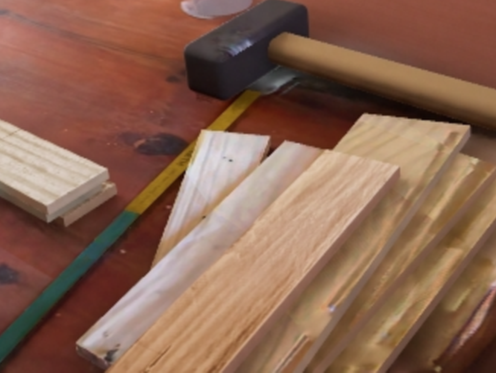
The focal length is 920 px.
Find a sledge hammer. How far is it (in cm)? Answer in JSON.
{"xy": [232, 67], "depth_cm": 64.9}
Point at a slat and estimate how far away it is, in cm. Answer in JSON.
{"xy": [481, 216], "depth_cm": 48.8}
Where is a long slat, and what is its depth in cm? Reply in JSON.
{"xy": [67, 207], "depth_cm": 55.2}
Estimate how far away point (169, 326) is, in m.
0.42
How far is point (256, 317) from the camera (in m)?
0.41
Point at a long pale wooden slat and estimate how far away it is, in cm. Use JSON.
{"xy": [49, 166], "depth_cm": 57.3}
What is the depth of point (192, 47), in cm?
65.8
